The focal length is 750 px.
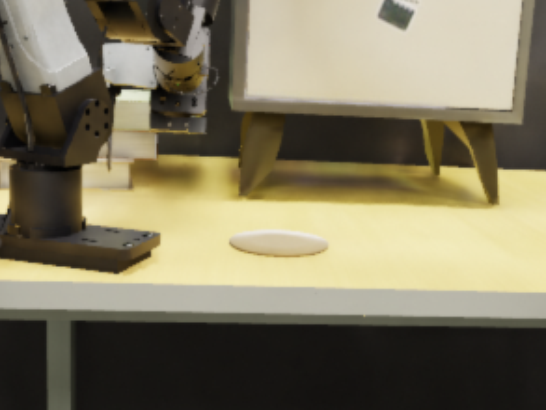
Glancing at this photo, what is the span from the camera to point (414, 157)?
1.468 meters

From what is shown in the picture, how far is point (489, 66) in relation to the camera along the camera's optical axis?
979mm

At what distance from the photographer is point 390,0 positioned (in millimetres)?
953

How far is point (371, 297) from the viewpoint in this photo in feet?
2.089

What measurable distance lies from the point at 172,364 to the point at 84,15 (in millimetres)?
693

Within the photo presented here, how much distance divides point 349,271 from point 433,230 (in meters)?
0.222

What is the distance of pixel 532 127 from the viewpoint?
1.508 m

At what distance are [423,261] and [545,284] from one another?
0.387ft

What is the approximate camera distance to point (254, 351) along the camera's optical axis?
1.550 metres

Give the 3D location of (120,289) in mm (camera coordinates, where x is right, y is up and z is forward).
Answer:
(-125, -70, 627)

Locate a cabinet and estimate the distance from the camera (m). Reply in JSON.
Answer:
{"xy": [315, 15], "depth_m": 0.951}

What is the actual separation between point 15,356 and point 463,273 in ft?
3.399

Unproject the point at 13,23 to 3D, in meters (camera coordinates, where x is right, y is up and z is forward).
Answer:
(-0.211, 0.149, 0.626)

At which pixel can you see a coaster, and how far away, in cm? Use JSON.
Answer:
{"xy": [250, 243], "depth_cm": 75.7}

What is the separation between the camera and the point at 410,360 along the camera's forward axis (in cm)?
159.7

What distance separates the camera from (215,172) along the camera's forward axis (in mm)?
1225
